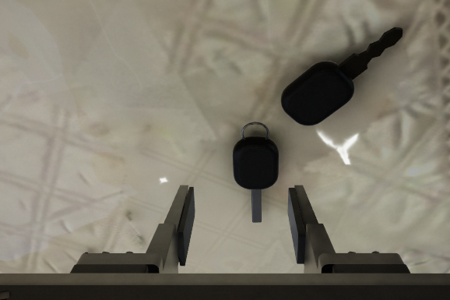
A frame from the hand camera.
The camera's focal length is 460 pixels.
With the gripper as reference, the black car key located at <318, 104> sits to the right.
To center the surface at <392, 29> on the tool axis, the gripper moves 7 cm to the right and 8 cm up.
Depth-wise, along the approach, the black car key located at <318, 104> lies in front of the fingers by 2 cm.
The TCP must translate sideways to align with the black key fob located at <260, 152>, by 1 cm to the right.
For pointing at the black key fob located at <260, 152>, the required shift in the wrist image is up.
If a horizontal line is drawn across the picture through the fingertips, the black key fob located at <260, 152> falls above it.
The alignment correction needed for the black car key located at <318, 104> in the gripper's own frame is 4 cm to the right and 4 cm up.
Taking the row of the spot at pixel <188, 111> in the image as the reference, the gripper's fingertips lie below it.
